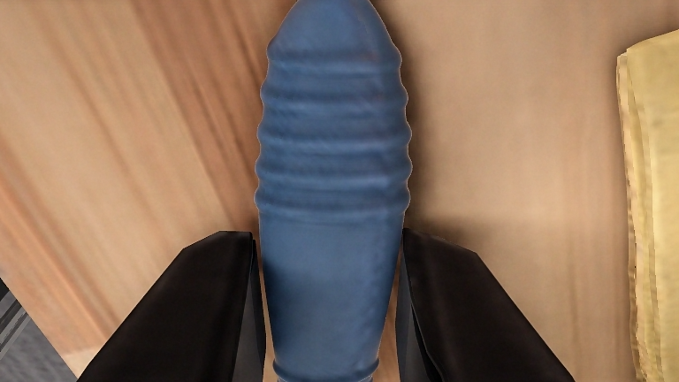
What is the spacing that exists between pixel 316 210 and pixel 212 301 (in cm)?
1.9

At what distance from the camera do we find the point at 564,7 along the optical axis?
0.254ft

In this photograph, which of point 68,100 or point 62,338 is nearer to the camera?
point 68,100

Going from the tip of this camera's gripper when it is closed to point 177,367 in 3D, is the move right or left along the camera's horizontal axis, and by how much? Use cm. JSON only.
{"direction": "left", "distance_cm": 1.7}

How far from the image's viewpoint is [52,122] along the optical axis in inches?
3.35

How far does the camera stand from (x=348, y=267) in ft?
0.258

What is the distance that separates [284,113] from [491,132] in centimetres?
3.7

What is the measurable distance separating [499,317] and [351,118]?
1.30 inches

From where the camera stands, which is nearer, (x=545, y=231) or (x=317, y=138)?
(x=317, y=138)

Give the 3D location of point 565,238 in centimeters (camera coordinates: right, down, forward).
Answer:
(4.3, 0.9, 9.8)

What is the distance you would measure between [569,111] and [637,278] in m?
0.035

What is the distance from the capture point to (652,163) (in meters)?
0.081

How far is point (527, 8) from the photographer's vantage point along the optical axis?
7.7 cm

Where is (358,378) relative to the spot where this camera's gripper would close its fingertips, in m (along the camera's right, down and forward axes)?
(0.005, 0.018, 0.000)

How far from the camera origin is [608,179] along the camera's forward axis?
0.092 meters

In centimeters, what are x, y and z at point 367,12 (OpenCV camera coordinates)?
(0.4, -2.5, 7.1)

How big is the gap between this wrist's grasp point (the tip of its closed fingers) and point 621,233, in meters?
0.056

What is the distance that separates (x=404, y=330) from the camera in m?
0.080

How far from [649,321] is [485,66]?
0.199 ft

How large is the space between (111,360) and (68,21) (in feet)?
0.166

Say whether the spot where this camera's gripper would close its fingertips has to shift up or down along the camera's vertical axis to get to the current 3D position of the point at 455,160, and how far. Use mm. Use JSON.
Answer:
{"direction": "up", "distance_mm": 21}

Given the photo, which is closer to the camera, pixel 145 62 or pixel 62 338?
pixel 145 62

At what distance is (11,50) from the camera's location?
0.079 metres

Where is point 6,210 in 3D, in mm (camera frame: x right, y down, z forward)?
(-60, 4, 93)

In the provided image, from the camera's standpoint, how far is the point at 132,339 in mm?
64
